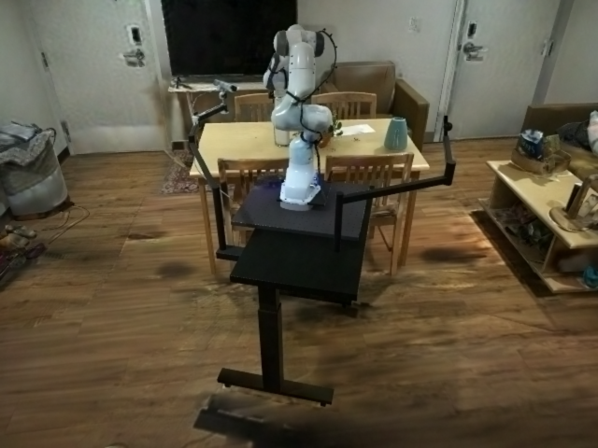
- Check which of the dining chair at (332, 99) and the teal watering can at (392, 143) is farther from the camera.
- the dining chair
- Of point (230, 38) and point (66, 263), which one is farther from the camera?
- point (230, 38)
- How far from the camera would you say point (306, 335) is?
- about 2.42 meters
